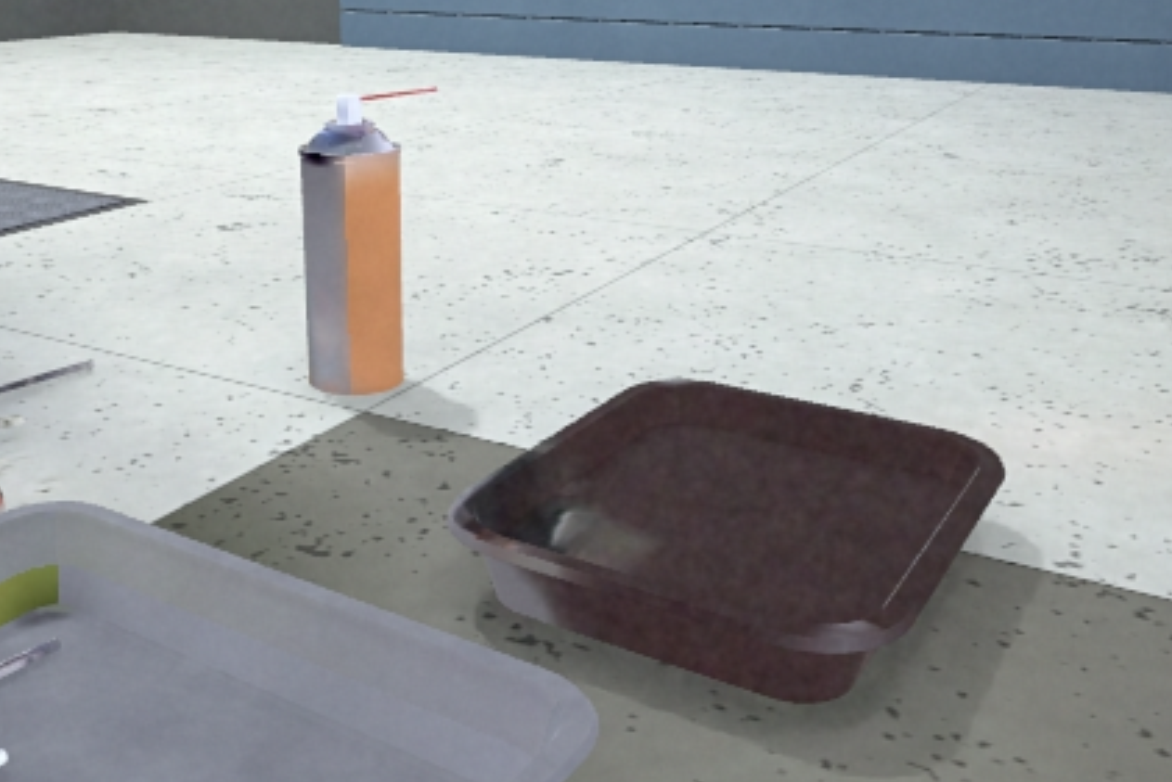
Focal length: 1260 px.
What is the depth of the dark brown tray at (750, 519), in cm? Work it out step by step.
Physical size ≈ 20.6 cm
Edge pixels: (526, 452), (934, 588)
Size in pixels = sqrt((934 - 526)^2 + (588 - 452)^2) = 430 px
Depth = focal length * physical size / size in pixels = 1260 * 20.6 / 430 = 60.4 cm
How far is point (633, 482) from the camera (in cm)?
65.5
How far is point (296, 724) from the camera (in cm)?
48.3
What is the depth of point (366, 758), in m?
0.464
